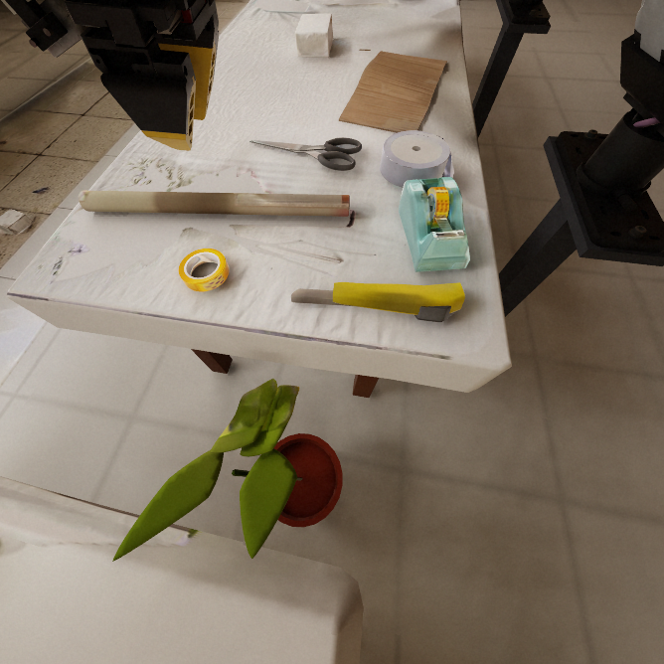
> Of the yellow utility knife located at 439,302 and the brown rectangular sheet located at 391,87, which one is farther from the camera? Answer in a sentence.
Ranking the brown rectangular sheet located at 391,87 and the yellow utility knife located at 439,302 by depth, the farther comes out as the brown rectangular sheet.
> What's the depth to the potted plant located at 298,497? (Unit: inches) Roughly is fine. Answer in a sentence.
Along the camera's viewing axis, the potted plant located at 298,497 is 19 in out.
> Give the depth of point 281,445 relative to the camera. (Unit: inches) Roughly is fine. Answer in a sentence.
The distance from the camera to point 281,445 is 19 in.
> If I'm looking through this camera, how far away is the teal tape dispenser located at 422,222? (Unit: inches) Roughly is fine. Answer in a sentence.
The distance from the camera to the teal tape dispenser located at 422,222 comes out to 12 in.
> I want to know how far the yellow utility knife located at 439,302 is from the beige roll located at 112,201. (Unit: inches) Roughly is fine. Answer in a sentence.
The real-world distance between the yellow utility knife located at 439,302 and the beige roll located at 112,201 is approximately 15 in.
